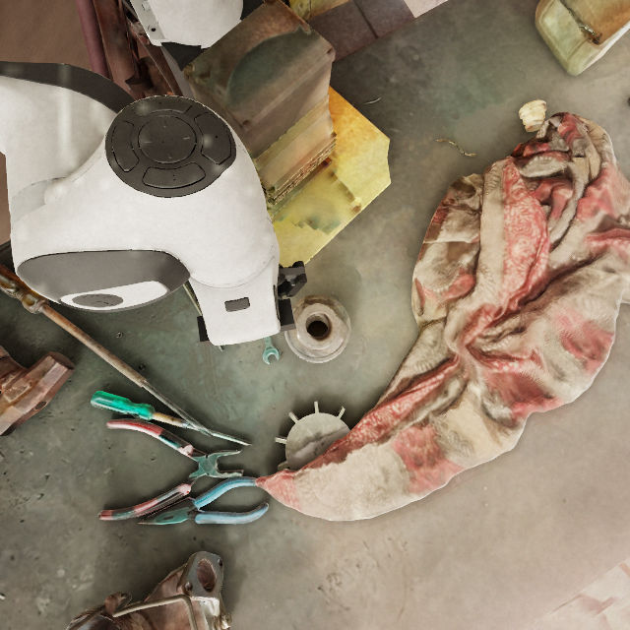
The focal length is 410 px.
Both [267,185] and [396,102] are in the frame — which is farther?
[396,102]

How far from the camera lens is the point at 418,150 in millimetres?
618

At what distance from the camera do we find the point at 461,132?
0.622m

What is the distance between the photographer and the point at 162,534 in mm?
533

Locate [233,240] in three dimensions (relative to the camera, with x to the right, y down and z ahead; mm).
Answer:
(-56, -51, 281)

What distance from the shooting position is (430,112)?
0.629 metres

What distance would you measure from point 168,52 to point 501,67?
520 millimetres

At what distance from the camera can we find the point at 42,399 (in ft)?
1.766

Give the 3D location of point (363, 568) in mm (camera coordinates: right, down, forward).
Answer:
(62, 323, 521)

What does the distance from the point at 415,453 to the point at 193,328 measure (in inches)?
13.63

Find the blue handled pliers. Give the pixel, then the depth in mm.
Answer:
(183, 513), 527 mm

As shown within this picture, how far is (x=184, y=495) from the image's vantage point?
53.3cm

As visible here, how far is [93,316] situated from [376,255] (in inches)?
16.38

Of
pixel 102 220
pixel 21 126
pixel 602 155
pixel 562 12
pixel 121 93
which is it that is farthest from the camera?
pixel 562 12

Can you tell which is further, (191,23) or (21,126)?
(191,23)

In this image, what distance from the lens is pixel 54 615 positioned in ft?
1.705

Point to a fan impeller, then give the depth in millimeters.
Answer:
(309, 443), 524 millimeters

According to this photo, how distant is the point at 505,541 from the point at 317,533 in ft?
0.789

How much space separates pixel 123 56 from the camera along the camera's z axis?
123.4 centimetres
